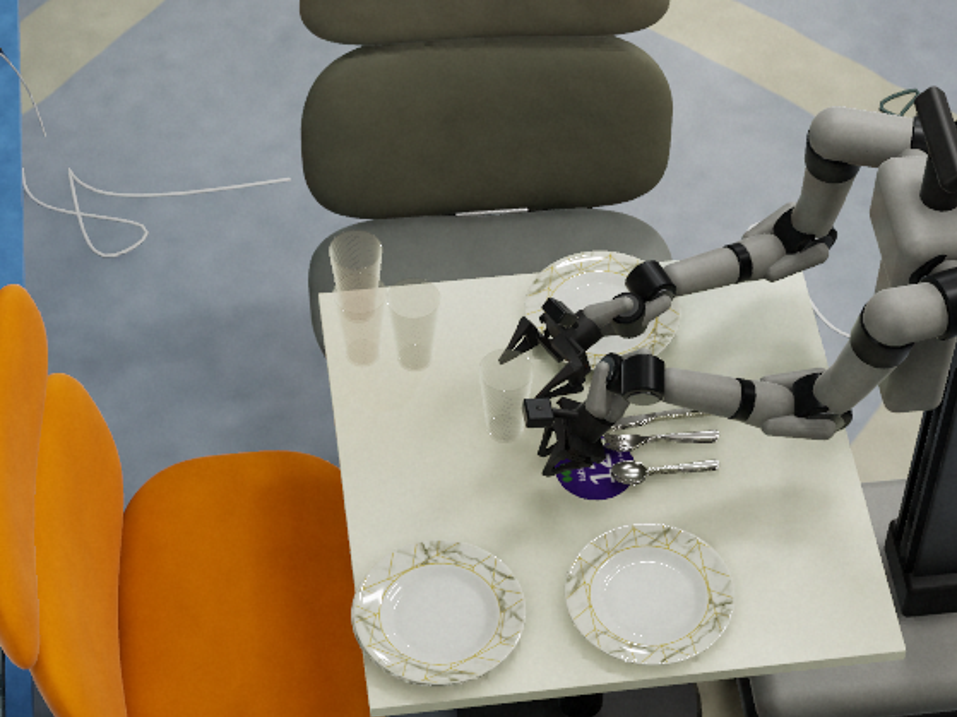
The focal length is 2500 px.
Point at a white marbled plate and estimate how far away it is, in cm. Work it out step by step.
Position in the image: (422, 632)
Endpoints: (352, 611), (525, 611)
Apparent span = 525 - 352 = 173 px
Physical span ≈ 25.4 cm
Distance from the camera = focal length · physical span / apparent span = 2500 · 25.4 / 173 = 367.1 cm
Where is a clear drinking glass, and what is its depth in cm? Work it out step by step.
Position in the image: (367, 329)
Endpoints: (356, 273), (371, 364)
Apparent span = √((371 - 356)² + (364 - 273)²) = 92 px
Physical span ≈ 15.3 cm
Distance from the camera = focal length · physical span / apparent span = 2500 · 15.3 / 92 = 415.8 cm
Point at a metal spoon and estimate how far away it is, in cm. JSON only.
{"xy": [632, 471], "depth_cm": 385.9}
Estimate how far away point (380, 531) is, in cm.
379.2
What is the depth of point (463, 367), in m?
3.99
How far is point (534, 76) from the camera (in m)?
4.38
